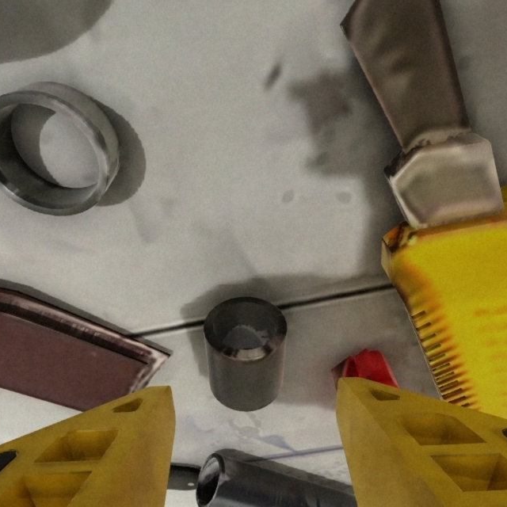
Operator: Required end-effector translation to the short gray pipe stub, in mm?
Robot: 1 left, 1 up and 8 forward
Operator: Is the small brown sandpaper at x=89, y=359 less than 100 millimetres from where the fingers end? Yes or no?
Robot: Yes
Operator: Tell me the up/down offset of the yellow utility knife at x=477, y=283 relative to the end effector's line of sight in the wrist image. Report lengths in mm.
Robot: 25 up
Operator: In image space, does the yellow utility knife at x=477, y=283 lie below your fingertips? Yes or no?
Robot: No
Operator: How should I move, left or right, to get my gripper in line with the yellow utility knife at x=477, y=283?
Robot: right
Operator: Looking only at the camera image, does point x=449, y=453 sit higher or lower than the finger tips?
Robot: Lower
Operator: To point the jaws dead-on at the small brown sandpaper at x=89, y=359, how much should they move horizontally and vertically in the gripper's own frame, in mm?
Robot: 55 left and 11 down
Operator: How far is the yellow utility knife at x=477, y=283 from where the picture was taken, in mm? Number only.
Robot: 98
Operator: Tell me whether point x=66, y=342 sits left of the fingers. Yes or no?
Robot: Yes
